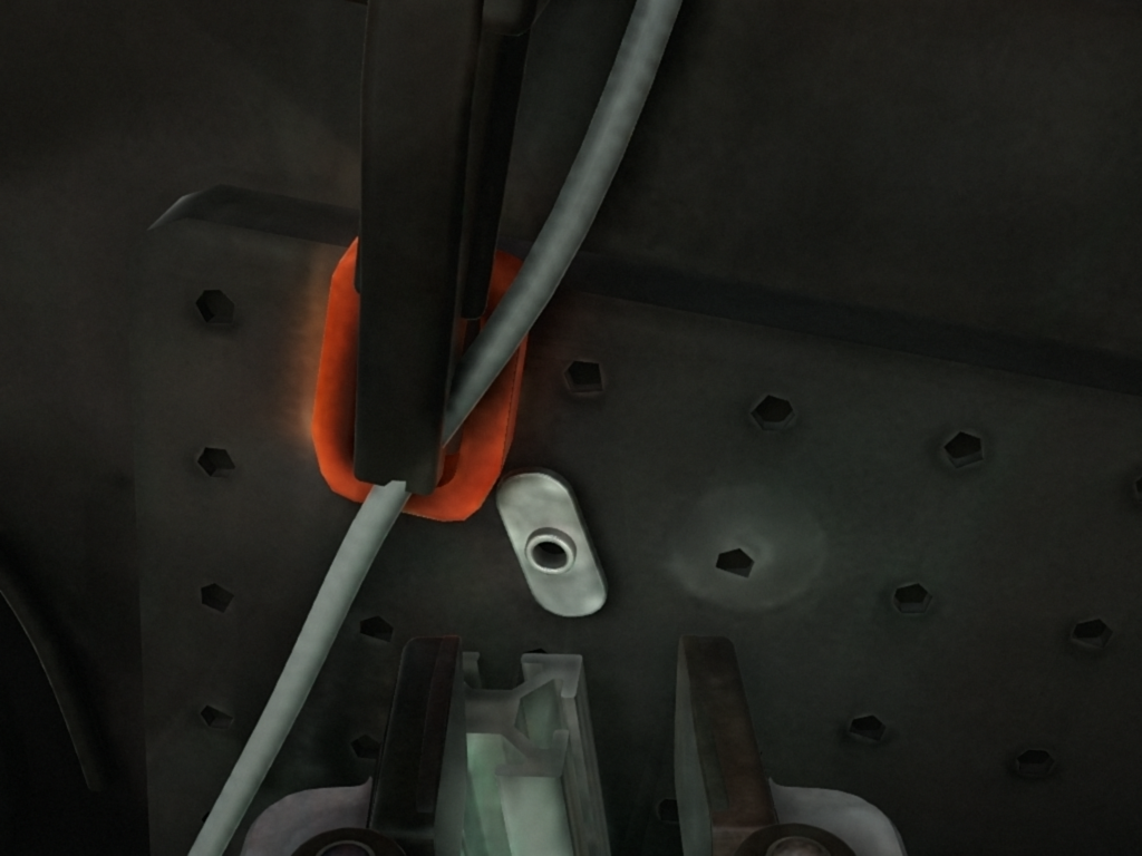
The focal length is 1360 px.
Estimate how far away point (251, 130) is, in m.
0.182
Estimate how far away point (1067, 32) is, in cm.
16.1
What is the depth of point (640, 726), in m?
0.210
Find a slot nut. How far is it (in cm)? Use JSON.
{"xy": [544, 513], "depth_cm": 18.9}
